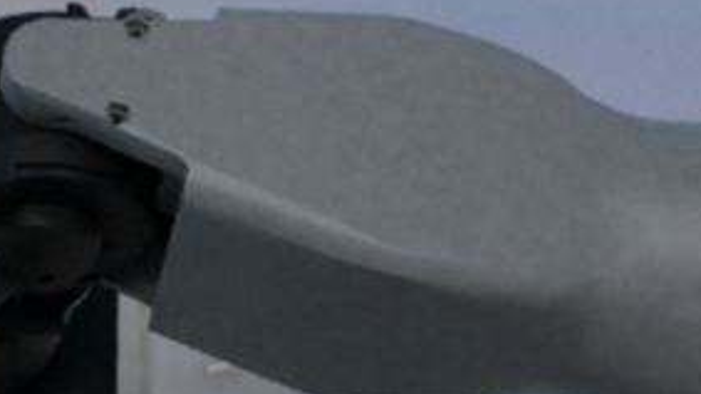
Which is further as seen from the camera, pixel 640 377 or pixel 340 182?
pixel 640 377

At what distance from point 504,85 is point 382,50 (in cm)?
3.8

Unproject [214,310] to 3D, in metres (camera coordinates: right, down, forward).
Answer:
(-0.041, 0.034, 0.473)

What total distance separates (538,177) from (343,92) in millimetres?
61

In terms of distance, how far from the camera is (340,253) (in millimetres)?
430

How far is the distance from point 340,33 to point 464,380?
111mm

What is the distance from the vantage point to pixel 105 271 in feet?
1.59

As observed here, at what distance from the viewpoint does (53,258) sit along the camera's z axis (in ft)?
1.50

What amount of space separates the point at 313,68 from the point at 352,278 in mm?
64

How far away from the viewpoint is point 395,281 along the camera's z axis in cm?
43.4

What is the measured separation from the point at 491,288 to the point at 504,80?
6.9 cm

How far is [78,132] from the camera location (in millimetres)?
439

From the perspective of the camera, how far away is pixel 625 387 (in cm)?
47.2

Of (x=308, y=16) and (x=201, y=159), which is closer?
(x=201, y=159)

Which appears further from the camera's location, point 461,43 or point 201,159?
point 461,43

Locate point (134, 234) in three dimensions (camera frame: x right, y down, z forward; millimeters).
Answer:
(-64, 11, 466)

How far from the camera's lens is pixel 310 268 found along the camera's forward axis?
43.8 centimetres

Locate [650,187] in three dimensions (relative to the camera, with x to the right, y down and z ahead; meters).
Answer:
(0.087, -0.003, 0.462)

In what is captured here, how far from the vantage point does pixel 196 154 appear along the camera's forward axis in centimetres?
43.2

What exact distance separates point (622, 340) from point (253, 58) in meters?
0.13

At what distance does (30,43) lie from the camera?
1.441ft
